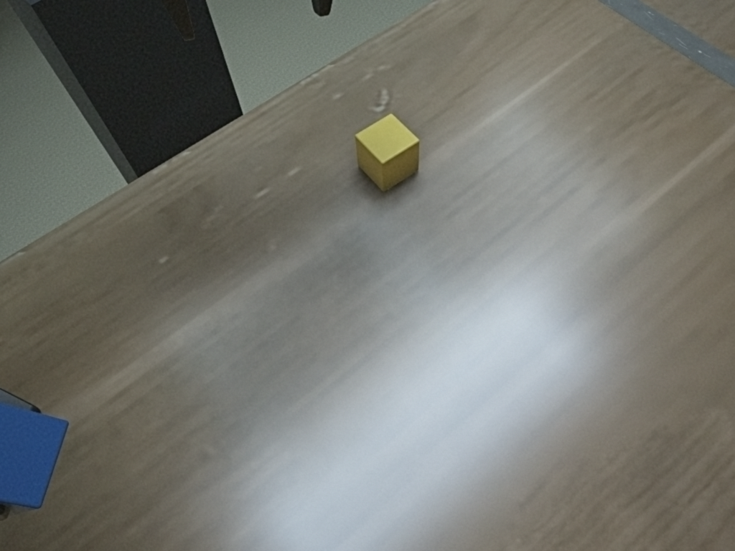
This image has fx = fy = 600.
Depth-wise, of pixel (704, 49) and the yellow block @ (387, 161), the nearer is the yellow block @ (387, 161).
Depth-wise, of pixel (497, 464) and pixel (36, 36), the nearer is pixel (497, 464).
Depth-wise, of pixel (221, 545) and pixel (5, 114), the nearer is pixel (221, 545).
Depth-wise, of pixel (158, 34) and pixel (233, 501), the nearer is pixel (233, 501).
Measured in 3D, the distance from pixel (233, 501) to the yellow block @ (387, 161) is 194 mm.
